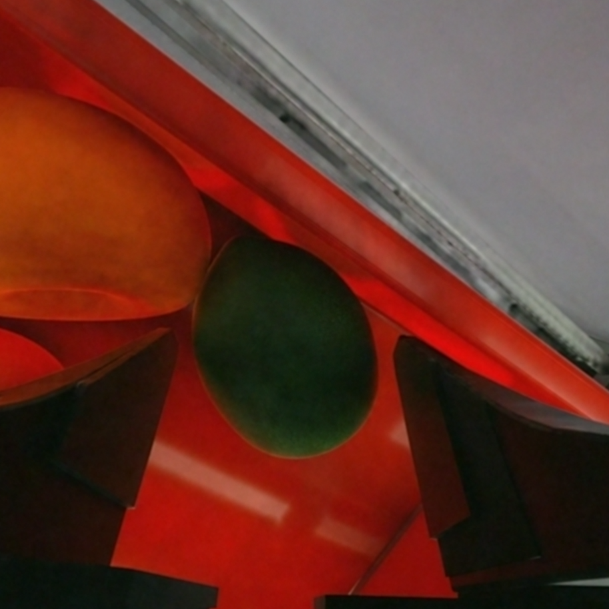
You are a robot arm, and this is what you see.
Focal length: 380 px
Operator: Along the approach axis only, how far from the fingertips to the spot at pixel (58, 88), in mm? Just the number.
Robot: 55
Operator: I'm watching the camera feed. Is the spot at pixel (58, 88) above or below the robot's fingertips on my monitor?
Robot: above
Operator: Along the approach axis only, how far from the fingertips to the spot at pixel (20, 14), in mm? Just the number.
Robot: 14
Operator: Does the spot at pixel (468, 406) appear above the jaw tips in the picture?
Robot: no
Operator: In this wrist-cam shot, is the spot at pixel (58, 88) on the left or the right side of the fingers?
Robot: left
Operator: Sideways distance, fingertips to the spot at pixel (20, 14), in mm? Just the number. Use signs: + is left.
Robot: 53
